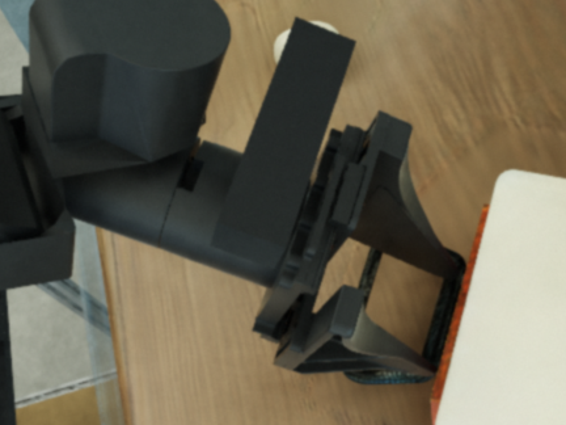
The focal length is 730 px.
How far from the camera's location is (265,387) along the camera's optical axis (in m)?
0.46

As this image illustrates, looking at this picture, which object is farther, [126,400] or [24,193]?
[126,400]

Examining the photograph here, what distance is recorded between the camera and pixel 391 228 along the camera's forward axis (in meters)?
0.39

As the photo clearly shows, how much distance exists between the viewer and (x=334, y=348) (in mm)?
365

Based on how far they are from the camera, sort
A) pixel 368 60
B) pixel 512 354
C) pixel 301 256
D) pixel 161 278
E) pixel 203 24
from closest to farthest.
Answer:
1. pixel 203 24
2. pixel 301 256
3. pixel 512 354
4. pixel 161 278
5. pixel 368 60

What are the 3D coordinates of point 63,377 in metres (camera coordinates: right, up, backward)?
(-0.367, -0.276, -1.231)

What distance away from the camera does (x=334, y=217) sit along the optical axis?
30.9 centimetres

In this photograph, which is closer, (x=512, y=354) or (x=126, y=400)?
(x=512, y=354)

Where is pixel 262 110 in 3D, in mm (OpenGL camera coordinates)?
(-7, 36, -265)

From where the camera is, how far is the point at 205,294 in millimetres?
502

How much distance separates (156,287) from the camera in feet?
1.68

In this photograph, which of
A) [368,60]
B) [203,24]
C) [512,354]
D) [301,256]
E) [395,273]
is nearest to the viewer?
[203,24]

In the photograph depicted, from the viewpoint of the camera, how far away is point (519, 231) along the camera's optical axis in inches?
14.50

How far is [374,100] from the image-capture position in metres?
0.55

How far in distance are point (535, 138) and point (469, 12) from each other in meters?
0.12

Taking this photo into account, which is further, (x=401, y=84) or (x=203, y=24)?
(x=401, y=84)

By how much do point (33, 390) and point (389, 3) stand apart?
37.10 inches

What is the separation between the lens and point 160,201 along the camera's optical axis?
325 millimetres

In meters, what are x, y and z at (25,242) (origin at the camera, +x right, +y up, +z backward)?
(-0.103, -0.012, -0.298)

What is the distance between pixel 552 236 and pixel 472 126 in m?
0.17

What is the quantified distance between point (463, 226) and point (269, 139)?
25.9 centimetres

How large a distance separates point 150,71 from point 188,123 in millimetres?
35

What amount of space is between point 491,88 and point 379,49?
93 mm
